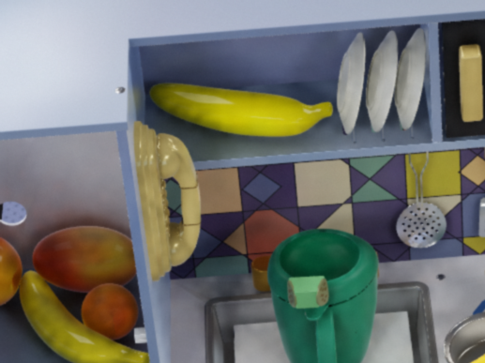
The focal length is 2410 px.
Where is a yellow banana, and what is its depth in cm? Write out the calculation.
Location: (252, 111)
Opposite edges: (154, 102), (317, 121)
Apparent span = sqrt((317 - 154)^2 + (121 - 102)^2) = 164 px
Physical span: about 15.1 cm
Distance = focal length * physical span / apparent span = 2410 * 15.1 / 164 = 221.9 cm
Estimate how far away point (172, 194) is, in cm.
225.3
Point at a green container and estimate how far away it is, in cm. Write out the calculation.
Location: (329, 348)
Opposite edges: (282, 342), (372, 329)
Apparent span = sqrt((372 - 282)^2 + (342 - 329)^2) = 91 px
Physical span: about 8.3 cm
Distance = focal length * physical span / apparent span = 2410 * 8.3 / 91 = 219.8 cm
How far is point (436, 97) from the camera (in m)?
2.066
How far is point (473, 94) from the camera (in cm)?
204.6
